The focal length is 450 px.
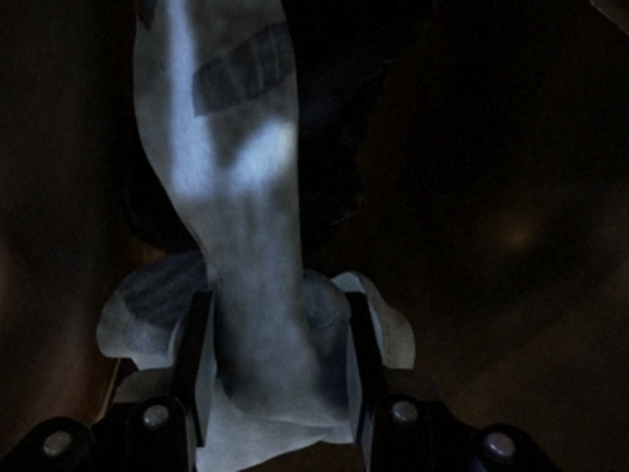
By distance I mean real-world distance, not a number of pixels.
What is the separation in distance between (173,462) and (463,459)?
0.057 metres

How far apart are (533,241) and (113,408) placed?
172mm

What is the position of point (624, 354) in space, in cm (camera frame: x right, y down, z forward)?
(10.3, 4.0, 15.6)

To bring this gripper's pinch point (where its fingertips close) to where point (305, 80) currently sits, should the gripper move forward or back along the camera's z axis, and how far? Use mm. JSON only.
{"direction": "forward", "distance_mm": 27}

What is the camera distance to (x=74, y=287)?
0.583 feet

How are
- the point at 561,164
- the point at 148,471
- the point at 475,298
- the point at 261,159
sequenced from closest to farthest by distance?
the point at 148,471
the point at 261,159
the point at 561,164
the point at 475,298

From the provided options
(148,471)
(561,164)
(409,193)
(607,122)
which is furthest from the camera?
(409,193)

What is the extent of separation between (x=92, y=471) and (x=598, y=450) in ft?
0.546

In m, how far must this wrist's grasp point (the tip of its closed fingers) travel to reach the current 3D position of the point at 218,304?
0.022

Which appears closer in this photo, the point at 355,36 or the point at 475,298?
the point at 355,36

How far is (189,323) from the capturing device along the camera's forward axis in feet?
0.381

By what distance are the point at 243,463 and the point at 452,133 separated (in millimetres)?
207

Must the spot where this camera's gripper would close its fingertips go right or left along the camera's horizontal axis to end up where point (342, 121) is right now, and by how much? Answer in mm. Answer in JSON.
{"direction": "right", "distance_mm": 22}

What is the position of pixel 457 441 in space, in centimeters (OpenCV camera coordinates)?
(3.0, 4.3, 9.6)

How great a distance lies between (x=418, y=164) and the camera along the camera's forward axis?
0.994 feet

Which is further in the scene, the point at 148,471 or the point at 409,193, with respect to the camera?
the point at 409,193

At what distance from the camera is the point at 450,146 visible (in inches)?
10.56

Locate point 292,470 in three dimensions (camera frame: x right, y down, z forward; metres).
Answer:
(-0.012, 0.129, 0.248)

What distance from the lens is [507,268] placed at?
0.209m

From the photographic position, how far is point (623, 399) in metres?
0.157

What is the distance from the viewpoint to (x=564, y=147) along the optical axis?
18.1 centimetres

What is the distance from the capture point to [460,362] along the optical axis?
23.3 centimetres

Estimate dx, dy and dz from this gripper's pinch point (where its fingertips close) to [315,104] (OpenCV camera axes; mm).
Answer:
(10, -74, 31)

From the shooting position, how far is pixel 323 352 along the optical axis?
11.7 cm

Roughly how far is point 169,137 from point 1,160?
47mm

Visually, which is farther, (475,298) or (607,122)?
(475,298)

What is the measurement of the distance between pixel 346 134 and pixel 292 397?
4.35 inches
